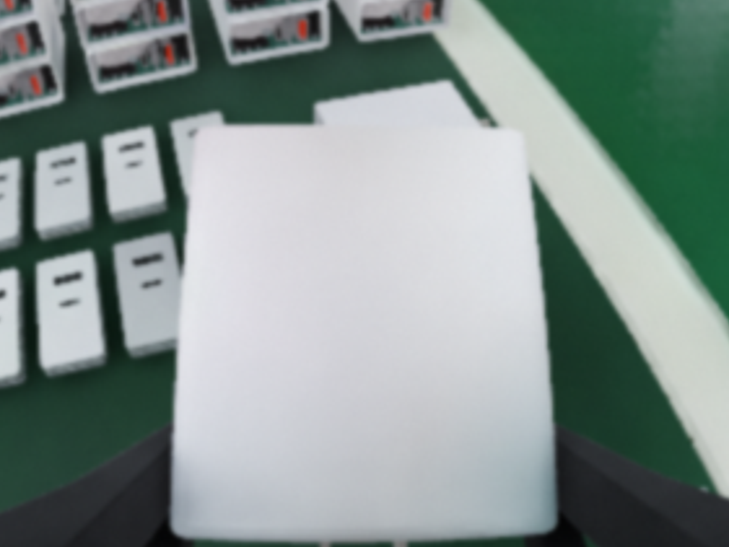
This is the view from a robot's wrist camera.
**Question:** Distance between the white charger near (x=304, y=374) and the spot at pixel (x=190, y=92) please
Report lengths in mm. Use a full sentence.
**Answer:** The direct distance between the white charger near (x=304, y=374) and the spot at pixel (x=190, y=92) works out to 264 mm.

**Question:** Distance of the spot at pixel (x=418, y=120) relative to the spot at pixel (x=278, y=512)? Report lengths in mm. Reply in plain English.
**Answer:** Straight-line distance, the spot at pixel (x=278, y=512) to the spot at pixel (x=418, y=120): 214 mm.

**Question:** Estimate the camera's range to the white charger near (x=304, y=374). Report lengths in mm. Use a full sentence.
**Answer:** The distance from the camera to the white charger near (x=304, y=374) is 92 mm.

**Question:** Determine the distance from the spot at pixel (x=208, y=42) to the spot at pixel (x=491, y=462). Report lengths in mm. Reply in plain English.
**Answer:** Straight-line distance, the spot at pixel (x=208, y=42) to the spot at pixel (x=491, y=462): 316 mm.

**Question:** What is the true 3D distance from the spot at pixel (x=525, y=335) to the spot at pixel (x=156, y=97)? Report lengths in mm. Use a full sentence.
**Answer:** In the real scene, the spot at pixel (x=525, y=335) and the spot at pixel (x=156, y=97) are separated by 274 mm, point to point.

